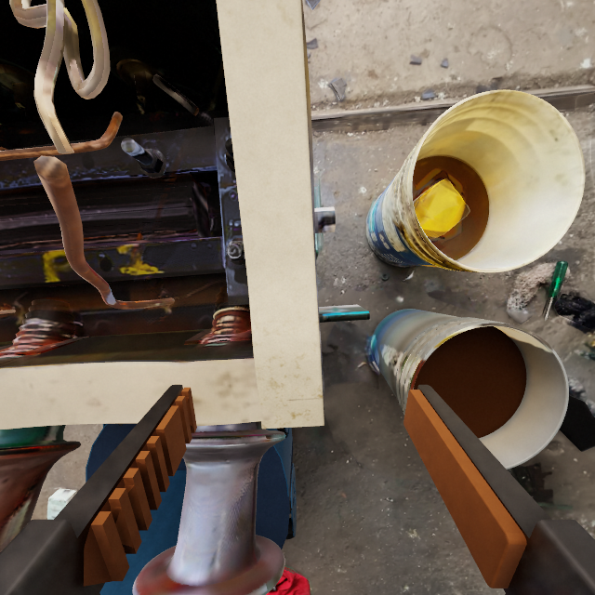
### camera to the black cloth at (564,305) distance pls
Give it in cm. Round it.
79

### Distance of pixel (504,433) from the lens? Give it in cm. Round it.
54

### How far does pixel (501,358) lie from the point of view of this shot? Give it in cm. Round it.
54

### Depth ordering question: the metal floor rail at (390,117) in front of pixel (455,456) relative to the camera?
No

### Which is closer to the camera if you compare the green screwdriver at (561,265) and pixel (141,307)?
pixel (141,307)

### Tell me the distance from the viewpoint to pixel (483,241). Give it in cm. Round it.
61

### Is pixel (131,183) further away from the camera than pixel (243,403)?
Yes

